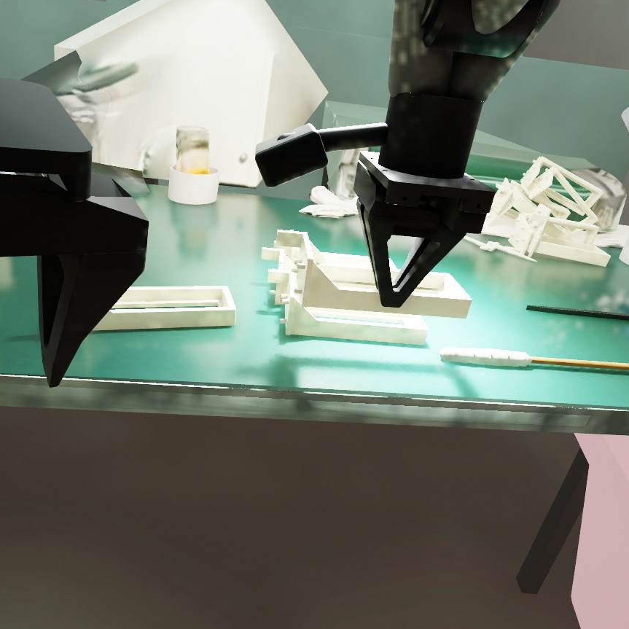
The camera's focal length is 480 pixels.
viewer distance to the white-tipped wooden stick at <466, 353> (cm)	42.8
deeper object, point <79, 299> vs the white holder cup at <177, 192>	white holder cup at <177, 192>
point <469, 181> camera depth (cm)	30.1
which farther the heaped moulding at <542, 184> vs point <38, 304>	heaped moulding at <542, 184>
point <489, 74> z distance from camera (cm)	27.6
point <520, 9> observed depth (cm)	23.2
